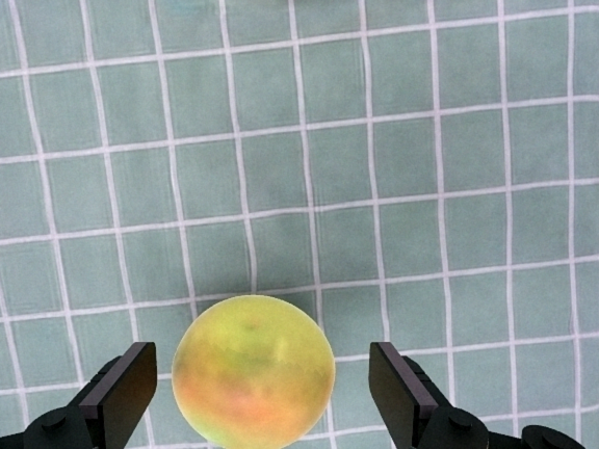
Depth-wise, which is further back, the spot at pixel [262, 160] or the yellow pear @ [276, 354]?
Answer:
spot at pixel [262, 160]
Measure how far the spot at pixel [380, 286] and the yellow pear @ [276, 354] are from each other. Report lengths in centimeters. Digits only.
Answer:
8.7
Along the viewing direction, how far away is the spot at pixel [494, 143] (centimeters)? Digits only.
Answer:
18.4
